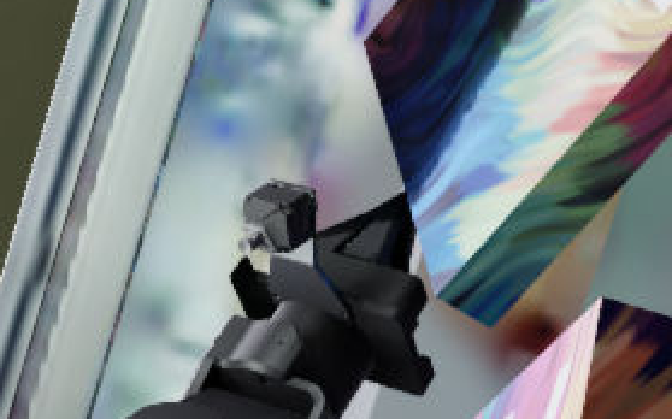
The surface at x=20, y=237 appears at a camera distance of 76.3 cm.
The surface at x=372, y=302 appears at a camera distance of 77.1 cm.
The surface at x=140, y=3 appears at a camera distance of 75.6 cm.
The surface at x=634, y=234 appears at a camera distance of 149.9 cm.
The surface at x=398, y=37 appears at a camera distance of 95.3 cm.
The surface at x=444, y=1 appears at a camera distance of 92.3 cm.
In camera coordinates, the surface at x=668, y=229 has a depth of 139.4 cm.
